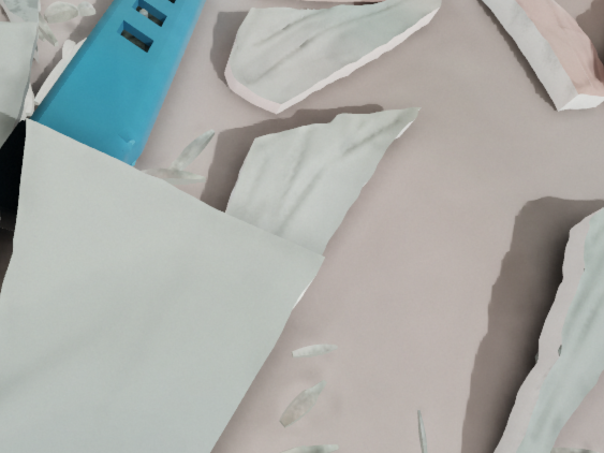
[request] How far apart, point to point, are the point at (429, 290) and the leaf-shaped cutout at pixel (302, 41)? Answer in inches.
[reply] roughly 4.1 inches
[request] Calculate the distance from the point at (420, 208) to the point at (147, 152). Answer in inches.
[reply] roughly 3.7 inches
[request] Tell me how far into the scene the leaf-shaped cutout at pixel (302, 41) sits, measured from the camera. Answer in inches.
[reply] roughly 7.5 inches
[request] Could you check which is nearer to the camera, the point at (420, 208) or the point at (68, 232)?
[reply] the point at (68, 232)
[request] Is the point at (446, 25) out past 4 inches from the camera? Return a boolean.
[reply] true
